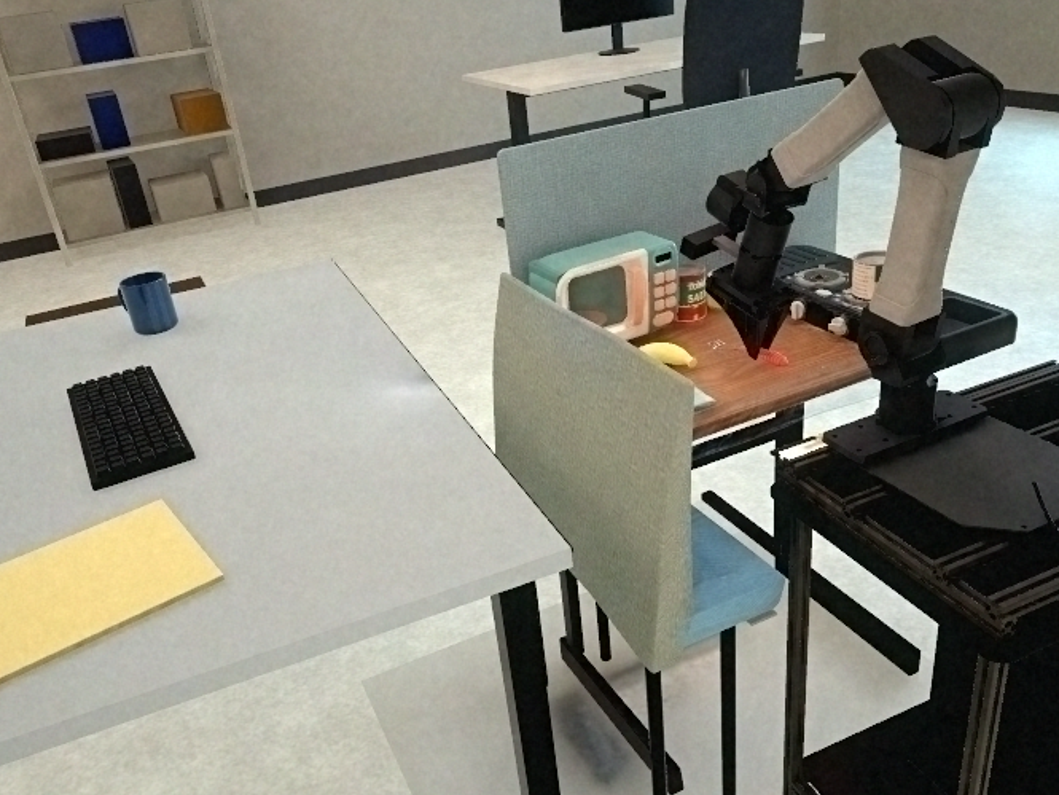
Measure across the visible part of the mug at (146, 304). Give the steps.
Physical span ≈ 8.4 cm
Endpoints: (125, 311), (171, 296)
Span in the image = sqrt((171 - 125)^2 + (311 - 296)^2) = 48 px
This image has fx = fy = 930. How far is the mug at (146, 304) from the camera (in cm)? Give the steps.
Distance from the camera = focal length * physical span / span in the image = 930 * 8.4 / 48 = 162.8 cm
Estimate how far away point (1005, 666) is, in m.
0.897
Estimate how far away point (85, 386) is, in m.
1.461
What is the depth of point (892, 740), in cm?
137.0
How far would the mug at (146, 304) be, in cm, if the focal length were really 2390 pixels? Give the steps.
Distance from the camera = focal length * physical span / span in the image = 2390 * 8.4 / 48 = 418.2 cm
